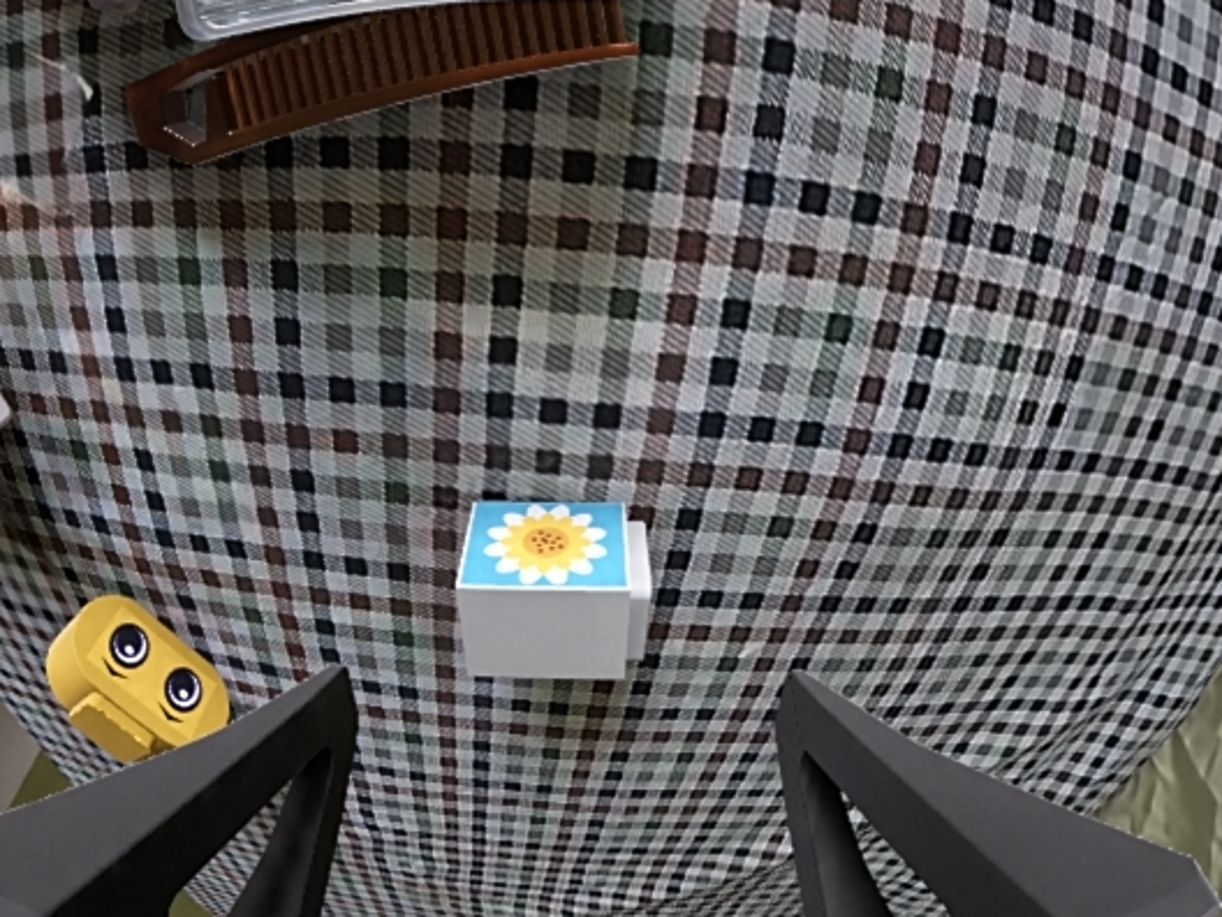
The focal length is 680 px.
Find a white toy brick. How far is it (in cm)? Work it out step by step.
Position in the image: (579, 610)
Edge pixels: (455, 590), (652, 590)
Apparent size = 652 − 455 = 197 px
Actual size ≈ 4.4 cm
Depth = focal length × actual size ÷ apparent size = 680 × 4.4 ÷ 197 = 15.2 cm
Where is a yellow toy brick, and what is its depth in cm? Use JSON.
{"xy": [96, 663], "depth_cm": 17.2}
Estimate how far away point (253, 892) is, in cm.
7.8
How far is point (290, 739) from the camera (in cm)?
8.1
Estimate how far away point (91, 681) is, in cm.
16.7
